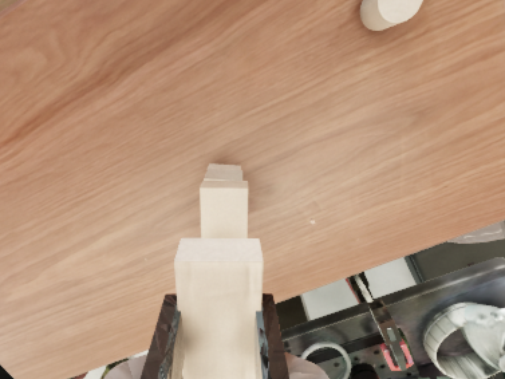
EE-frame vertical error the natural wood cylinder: up: 13.0 centimeters
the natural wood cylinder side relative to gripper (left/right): right
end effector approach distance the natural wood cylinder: 12.4 centimeters
